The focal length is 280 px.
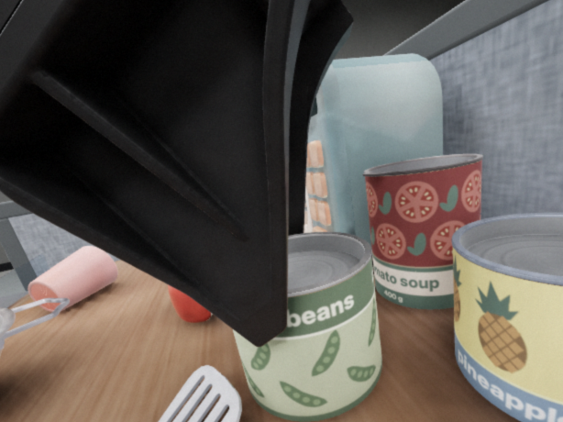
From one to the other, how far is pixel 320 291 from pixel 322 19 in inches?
4.90

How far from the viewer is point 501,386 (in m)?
0.078

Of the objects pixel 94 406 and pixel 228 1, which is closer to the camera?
pixel 228 1

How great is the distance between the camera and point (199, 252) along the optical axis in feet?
0.248

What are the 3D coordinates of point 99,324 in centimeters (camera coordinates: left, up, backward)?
(12.9, -8.7, -20.8)

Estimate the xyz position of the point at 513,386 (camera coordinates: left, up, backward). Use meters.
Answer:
(-0.074, -0.057, -0.075)

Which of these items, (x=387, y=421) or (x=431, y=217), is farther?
(x=431, y=217)

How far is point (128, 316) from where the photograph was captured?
210mm

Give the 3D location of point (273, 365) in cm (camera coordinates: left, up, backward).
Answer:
(0.1, -5.6, -9.2)

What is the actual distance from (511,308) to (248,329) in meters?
0.078

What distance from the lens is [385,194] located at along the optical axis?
143mm

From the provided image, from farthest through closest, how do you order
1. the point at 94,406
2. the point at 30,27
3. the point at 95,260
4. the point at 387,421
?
1. the point at 95,260
2. the point at 94,406
3. the point at 387,421
4. the point at 30,27

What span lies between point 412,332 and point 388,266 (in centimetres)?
3.8

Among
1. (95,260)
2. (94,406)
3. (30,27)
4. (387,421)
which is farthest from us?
(95,260)

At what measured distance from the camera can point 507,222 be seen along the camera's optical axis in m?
0.111

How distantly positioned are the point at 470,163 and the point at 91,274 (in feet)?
0.993

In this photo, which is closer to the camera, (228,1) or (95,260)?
(228,1)

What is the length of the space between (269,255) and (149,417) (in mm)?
99

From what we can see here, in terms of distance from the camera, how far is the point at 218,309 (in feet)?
0.257

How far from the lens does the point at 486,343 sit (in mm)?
81

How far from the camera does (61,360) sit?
0.171 metres

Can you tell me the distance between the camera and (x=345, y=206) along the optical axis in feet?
0.621

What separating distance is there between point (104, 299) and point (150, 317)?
0.265 feet
